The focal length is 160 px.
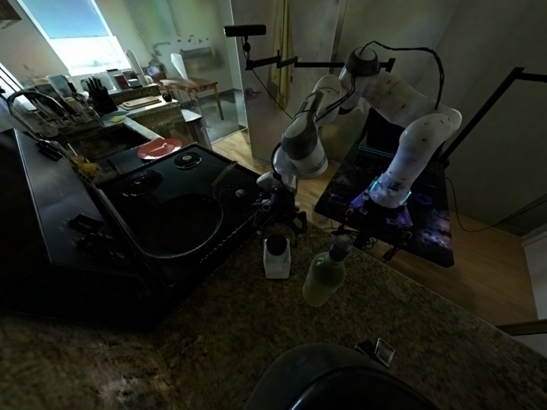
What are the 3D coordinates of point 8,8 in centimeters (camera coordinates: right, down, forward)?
(-77.8, -57.8, 47.8)

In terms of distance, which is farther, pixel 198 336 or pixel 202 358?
pixel 198 336

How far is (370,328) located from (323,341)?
0.13 meters

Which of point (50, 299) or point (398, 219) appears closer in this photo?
point (50, 299)

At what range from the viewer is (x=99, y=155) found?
4.774 ft

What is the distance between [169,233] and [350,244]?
58.0cm

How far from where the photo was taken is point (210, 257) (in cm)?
52.2

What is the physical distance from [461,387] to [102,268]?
0.78 m

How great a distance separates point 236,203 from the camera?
2.186 feet

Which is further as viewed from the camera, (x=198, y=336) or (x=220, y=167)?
(x=220, y=167)

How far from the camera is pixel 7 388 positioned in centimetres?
16.5

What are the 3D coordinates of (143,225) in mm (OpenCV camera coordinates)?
(-437, 68, 549)

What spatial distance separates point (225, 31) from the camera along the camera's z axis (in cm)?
65.4

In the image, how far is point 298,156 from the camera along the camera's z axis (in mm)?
428

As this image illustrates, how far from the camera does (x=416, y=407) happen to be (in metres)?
0.14

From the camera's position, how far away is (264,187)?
1.631ft

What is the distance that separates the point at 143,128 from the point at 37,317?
1.59 meters
